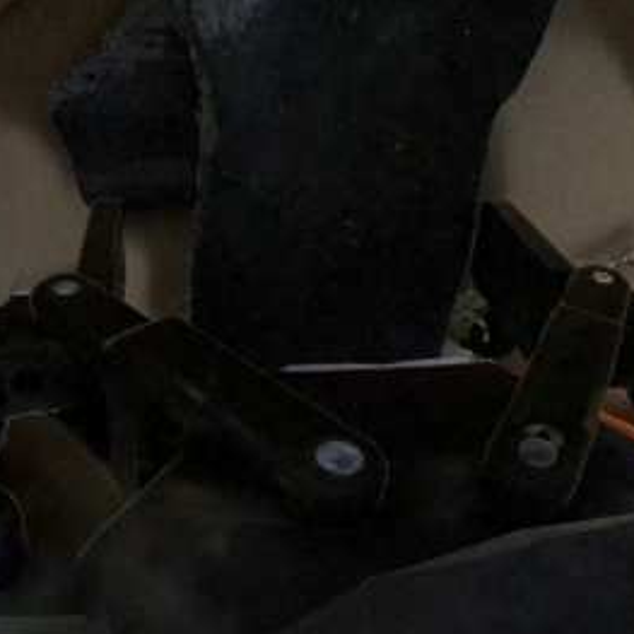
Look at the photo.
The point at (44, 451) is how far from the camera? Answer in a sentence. I'd say 0.29 m.
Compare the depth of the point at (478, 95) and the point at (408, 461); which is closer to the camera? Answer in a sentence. The point at (408, 461) is in front.
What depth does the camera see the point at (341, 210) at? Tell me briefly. Somewhere near 0.16 m.
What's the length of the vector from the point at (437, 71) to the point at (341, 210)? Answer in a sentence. It comes to 0.04 m.
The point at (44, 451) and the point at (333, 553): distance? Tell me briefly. About 0.25 m, straight-line.
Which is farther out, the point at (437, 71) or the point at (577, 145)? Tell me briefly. The point at (577, 145), I'd say.
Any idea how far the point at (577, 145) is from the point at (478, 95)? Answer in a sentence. The distance is about 0.06 m.
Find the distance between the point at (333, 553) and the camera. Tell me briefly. 0.07 m, roughly.
